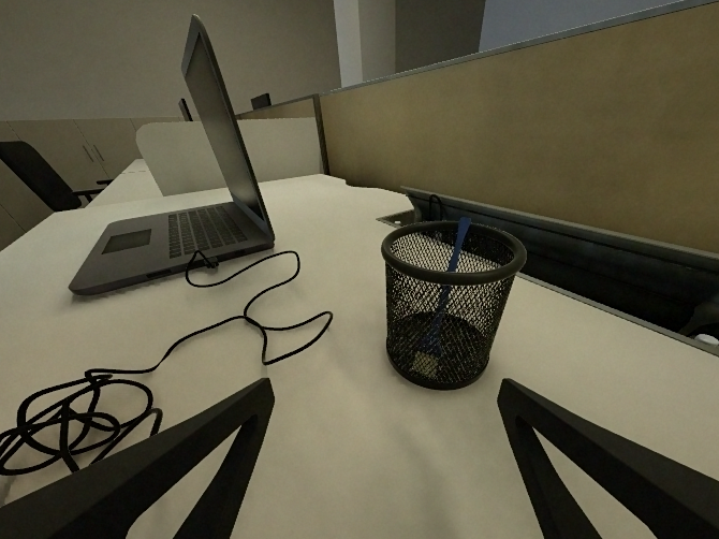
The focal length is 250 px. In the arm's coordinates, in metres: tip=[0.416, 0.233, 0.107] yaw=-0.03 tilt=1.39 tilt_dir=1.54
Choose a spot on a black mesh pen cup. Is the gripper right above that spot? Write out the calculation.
Black mesh pen cup: at (481, 355)
Where the gripper would land: (387, 455)
Error right in the picture: about 0.066 m
Error up in the picture: about 0.051 m
Picture right, in the arm's axes = (cos(yaw), sin(yaw)) = (cos(-0.03), sin(-0.03)) = (1.000, -0.030)
Picture up, in the arm's axes = (-sin(yaw), cos(yaw)) = (0.030, 1.000)
Move = error right * picture right + error up * picture up = 0.066 * (1.000, -0.030) + 0.051 * (0.030, 1.000) = (0.068, 0.049) m
Goal = tip + move = (0.416, 0.233) + (0.068, 0.049) = (0.484, 0.282) m
Length of the move = sqrt(0.068^2 + 0.049^2) = 0.084 m
Lined up (within 0.02 m)? 0.084 >= 0.02, so no
